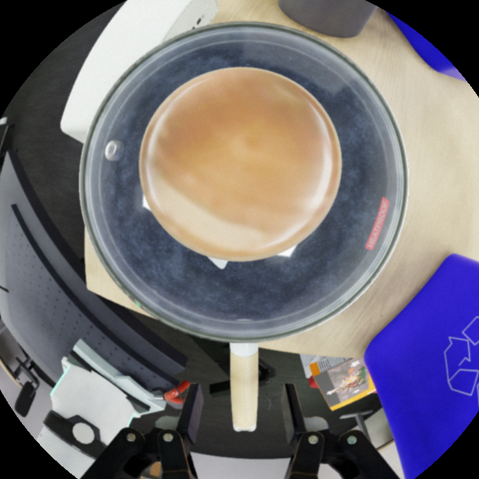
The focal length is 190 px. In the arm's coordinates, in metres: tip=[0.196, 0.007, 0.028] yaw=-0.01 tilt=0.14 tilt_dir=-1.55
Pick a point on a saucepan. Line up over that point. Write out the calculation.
Saucepan: at (239, 379)
Spot straight below the gripper: (242, 375)
Error right in the picture ≈ -0.002 m
Error up in the picture ≈ -0.005 m
Picture right, in the arm's axes = (cos(yaw), sin(yaw)) = (cos(-0.01), sin(-0.01)) = (1.000, -0.010)
Picture up, in the arm's axes = (-sin(yaw), cos(yaw)) = (0.010, 1.000)
Move = error right × picture right + error up × picture up = -0.002 × (1.000, -0.010) + (-0.005) × (0.010, 1.000) = (-0.002, -0.005) m
Goal = tip + move = (0.196, 0.007) + (-0.002, -0.005) = (0.194, 0.002) m
Distance to move = √((-0.002)² + (-0.005)²) = 0.005 m
Already lined up (within 0.02 m)? 0.005 < 0.02, so yes
